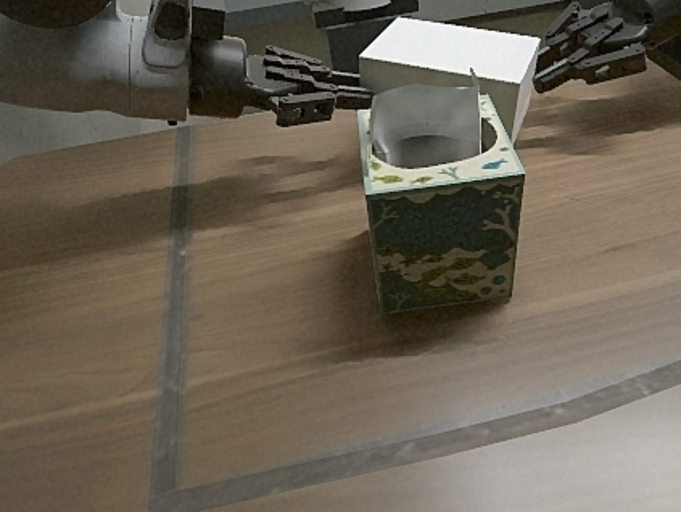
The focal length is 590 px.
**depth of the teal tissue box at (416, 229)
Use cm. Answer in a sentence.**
I'd say 42.2 cm.

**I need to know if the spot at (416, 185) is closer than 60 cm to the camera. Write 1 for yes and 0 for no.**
1

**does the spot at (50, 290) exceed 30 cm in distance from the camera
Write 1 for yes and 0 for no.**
1

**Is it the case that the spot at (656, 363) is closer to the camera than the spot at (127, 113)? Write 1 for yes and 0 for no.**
1

